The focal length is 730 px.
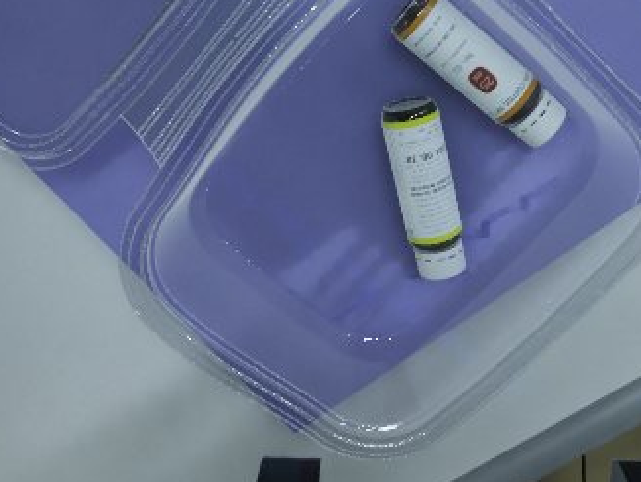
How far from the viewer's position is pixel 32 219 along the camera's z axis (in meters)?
0.35

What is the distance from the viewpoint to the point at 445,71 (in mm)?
280

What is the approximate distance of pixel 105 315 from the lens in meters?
0.37

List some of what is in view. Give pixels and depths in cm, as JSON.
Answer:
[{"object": "small white bottle", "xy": [417, 181], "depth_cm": 29.6}]

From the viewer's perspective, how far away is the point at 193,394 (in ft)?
1.26

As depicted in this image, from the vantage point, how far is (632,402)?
0.37 meters

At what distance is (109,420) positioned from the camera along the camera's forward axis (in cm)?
39.3

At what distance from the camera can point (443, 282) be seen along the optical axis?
0.34 meters

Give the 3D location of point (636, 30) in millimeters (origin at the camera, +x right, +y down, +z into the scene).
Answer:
(133, -89, 288)

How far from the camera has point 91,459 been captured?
404 mm
